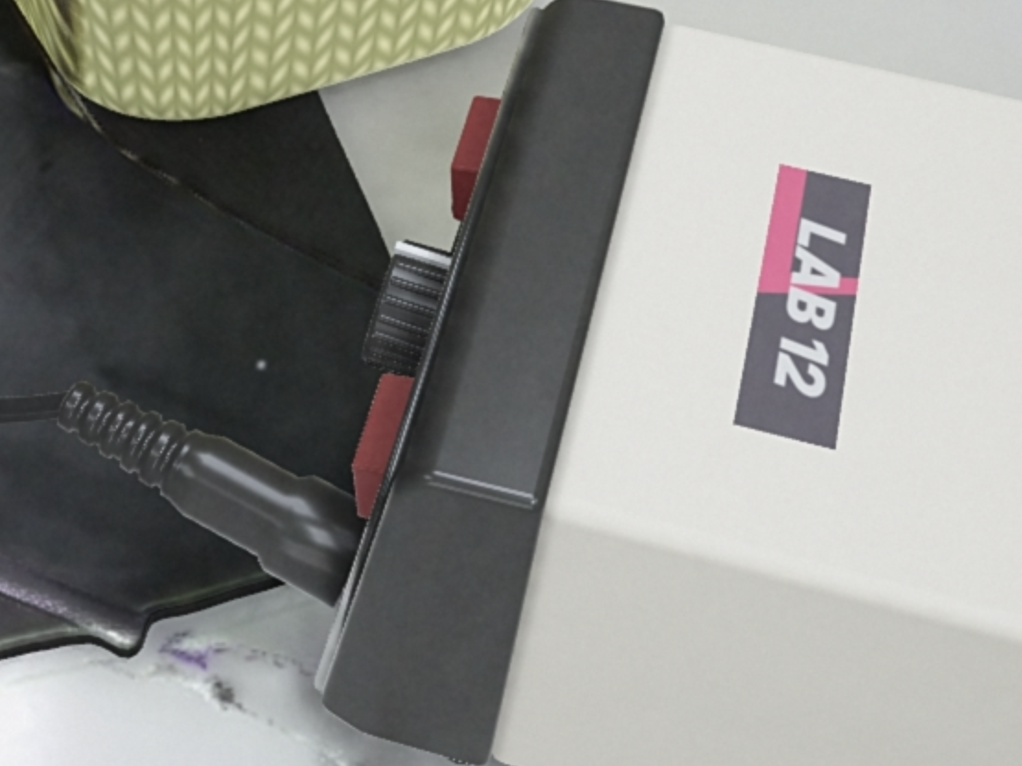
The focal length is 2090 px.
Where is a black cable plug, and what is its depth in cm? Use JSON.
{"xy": [319, 525], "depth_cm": 32.6}
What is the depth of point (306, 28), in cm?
41.2
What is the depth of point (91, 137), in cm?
42.8
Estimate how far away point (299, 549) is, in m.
0.33
